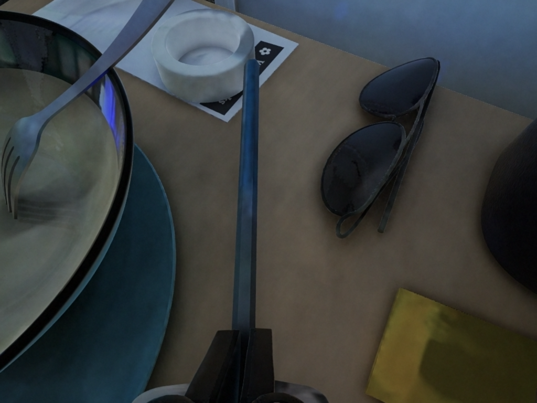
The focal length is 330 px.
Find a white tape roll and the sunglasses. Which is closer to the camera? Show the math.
White tape roll: at (196, 83), depth ≈ 22.2 cm
Sunglasses: at (351, 159), depth ≈ 19.6 cm
Comparison: 19.6 < 22.2
Closer: sunglasses
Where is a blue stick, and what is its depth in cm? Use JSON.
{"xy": [251, 95], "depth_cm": 15.1}
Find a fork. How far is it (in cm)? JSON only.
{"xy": [142, 20], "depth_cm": 14.1}
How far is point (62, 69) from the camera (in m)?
0.18
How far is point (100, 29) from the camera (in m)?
0.28
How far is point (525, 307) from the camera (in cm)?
17.3
